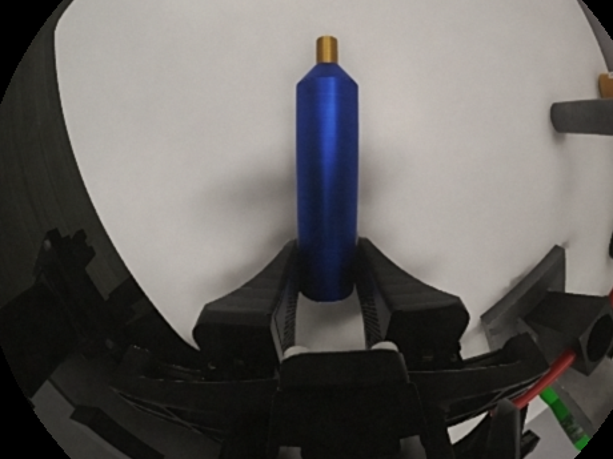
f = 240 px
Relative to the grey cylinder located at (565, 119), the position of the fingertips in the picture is lower.
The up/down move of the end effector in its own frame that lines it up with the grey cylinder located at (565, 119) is 9.9 cm up.
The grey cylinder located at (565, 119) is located 21.6 cm from the end effector's fingertips.
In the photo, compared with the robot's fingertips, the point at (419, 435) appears lower.
